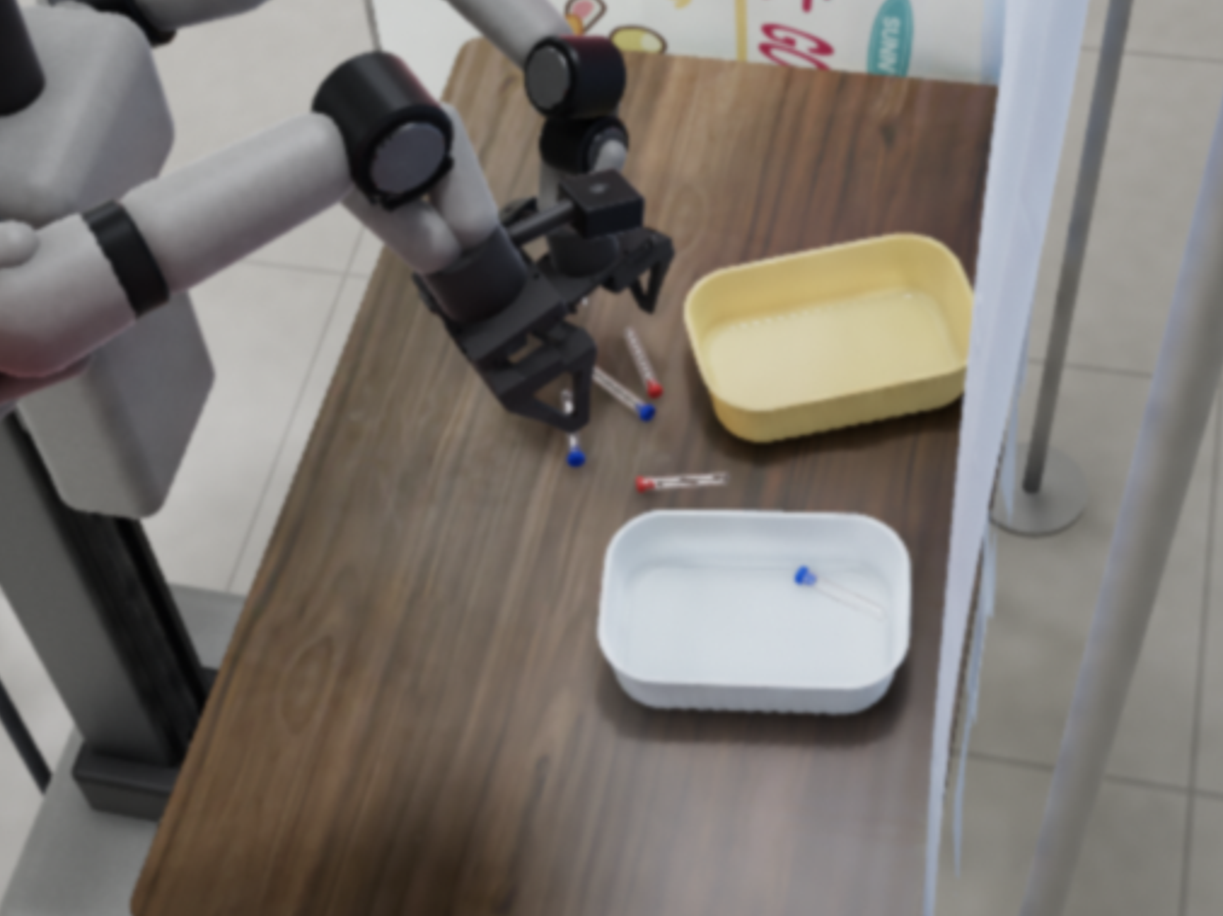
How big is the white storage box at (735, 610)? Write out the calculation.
True span ≈ 24.5 cm
Opposite edges: (599, 607), (908, 615)
Span in the image = √((908 - 599)² + (615 - 607)²) = 309 px
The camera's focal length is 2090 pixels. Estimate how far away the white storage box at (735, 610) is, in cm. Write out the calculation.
Distance from the camera = focal length × true span / span in the image = 2090 × 24.5 / 309 = 165.7 cm
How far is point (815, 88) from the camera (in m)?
2.059
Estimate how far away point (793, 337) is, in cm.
188.2
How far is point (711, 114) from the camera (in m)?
2.052
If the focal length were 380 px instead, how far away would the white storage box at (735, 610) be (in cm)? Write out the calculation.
Distance from the camera = focal length × true span / span in the image = 380 × 24.5 / 309 = 30.1 cm
